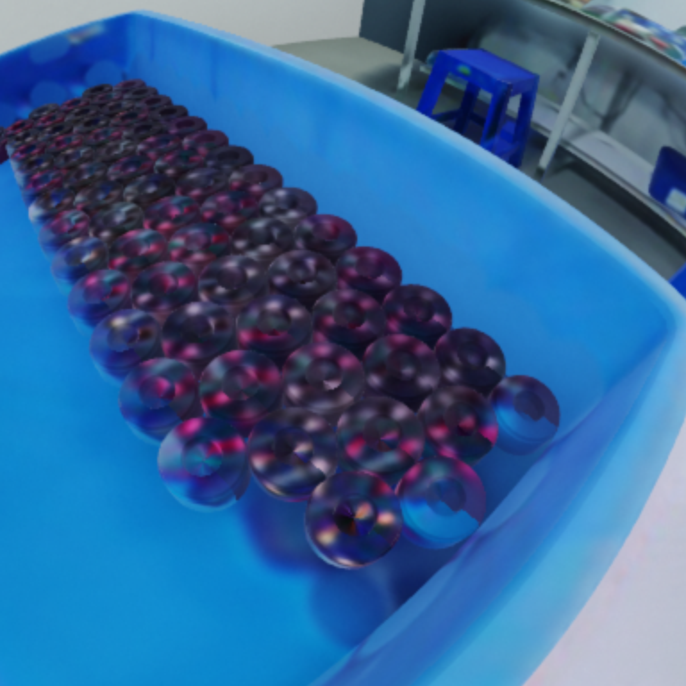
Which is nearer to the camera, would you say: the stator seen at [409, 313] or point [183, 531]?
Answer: Point [183, 531]
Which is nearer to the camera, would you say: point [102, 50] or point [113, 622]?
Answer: Point [113, 622]
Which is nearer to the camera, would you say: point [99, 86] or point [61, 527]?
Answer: Point [61, 527]
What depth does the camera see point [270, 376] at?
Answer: About 7.0 inches
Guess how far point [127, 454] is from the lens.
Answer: About 6.5 inches
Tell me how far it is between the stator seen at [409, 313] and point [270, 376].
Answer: About 3.1 inches
